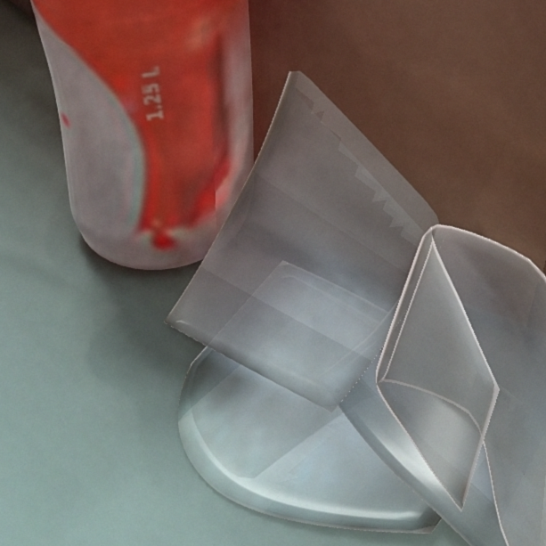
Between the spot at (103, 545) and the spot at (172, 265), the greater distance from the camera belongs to the spot at (172, 265).
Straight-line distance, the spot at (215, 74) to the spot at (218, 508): 19.0 cm.
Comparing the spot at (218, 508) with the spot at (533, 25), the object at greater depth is the spot at (218, 508).
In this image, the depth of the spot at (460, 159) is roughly 52.8 cm.
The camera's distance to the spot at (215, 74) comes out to 55.8 cm.
